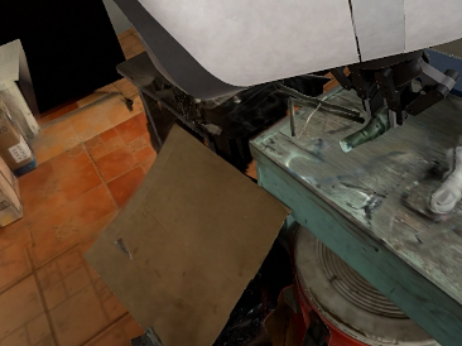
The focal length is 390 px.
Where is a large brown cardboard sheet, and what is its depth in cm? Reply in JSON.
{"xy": [182, 304], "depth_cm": 86.7}
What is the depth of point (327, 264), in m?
0.785
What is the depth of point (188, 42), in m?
0.186
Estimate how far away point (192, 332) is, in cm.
82.7
